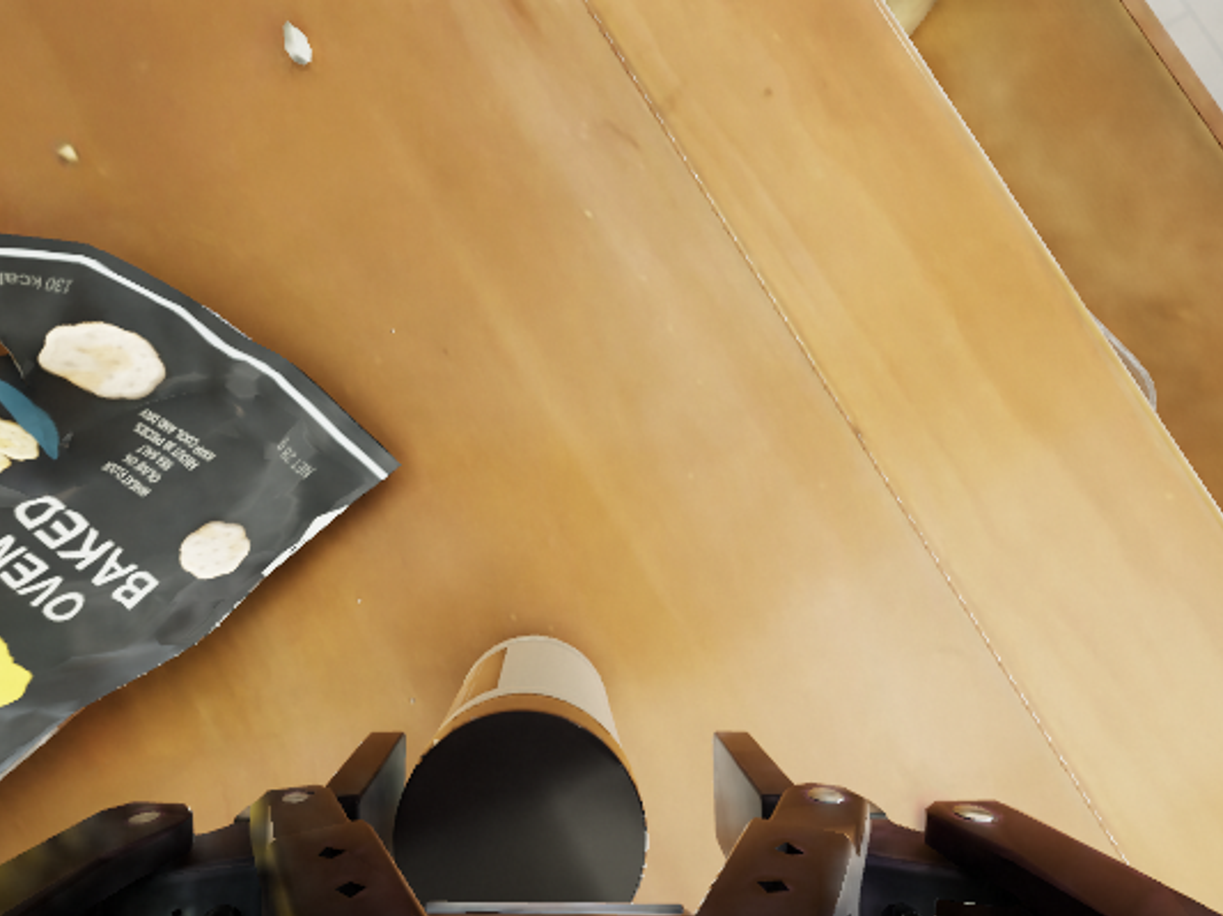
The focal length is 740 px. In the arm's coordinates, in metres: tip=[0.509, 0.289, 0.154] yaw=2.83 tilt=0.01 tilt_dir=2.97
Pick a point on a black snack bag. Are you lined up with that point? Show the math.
Black snack bag: at (42, 581)
Where the gripper would land: (557, 701)
Gap right in the image ~ -0.124 m
Gap up in the image ~ 0.038 m
Image right, in the arm's axes = (cos(yaw), sin(yaw)) = (cos(2.83), sin(2.83)) = (-0.952, 0.307)
Image up, in the arm's axes = (-sin(yaw), cos(yaw)) = (-0.307, -0.952)
Move = gap right * image right + gap up * image up = -0.124 * (-0.952, 0.307) + 0.038 * (-0.307, -0.952) = (0.106, -0.074) m
Goal = tip + move = (0.509, 0.289) + (0.106, -0.074) = (0.615, 0.215) m
Distance to move = sqrt(0.106**2 + (-0.074)**2) = 0.129 m
Lined up (within 0.02 m)? 0.129 >= 0.02, so no
